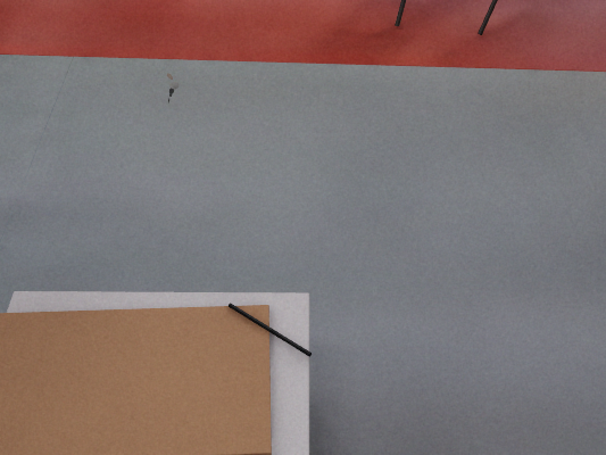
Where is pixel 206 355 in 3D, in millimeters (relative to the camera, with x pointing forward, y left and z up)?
(1906, 233, -309)

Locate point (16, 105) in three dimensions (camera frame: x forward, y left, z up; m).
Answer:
(3.379, 1.224, 0.522)

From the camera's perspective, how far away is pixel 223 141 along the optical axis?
3258 millimetres

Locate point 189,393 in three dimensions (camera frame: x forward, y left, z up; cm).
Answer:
(182.3, 26.3, -38.2)

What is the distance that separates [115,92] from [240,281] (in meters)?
1.29

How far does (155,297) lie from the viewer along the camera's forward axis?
2.07m

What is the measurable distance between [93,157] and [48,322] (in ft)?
4.21

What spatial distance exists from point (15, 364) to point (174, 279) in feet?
2.75

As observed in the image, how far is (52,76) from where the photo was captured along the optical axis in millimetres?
3560

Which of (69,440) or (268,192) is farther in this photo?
(268,192)

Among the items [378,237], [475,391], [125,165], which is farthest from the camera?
[125,165]

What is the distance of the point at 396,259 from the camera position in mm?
2784

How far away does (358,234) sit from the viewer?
9.424 ft

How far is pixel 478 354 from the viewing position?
8.145ft

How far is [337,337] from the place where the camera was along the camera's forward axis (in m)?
2.51

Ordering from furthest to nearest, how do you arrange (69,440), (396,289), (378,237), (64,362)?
1. (378,237)
2. (396,289)
3. (64,362)
4. (69,440)

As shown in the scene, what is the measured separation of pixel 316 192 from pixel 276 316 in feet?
3.56

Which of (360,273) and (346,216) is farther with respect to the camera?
(346,216)

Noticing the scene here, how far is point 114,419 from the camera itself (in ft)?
5.79

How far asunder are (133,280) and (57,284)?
247 mm

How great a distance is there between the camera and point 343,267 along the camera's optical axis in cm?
274.2

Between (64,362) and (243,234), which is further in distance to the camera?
(243,234)

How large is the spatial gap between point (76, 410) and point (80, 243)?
1.08m
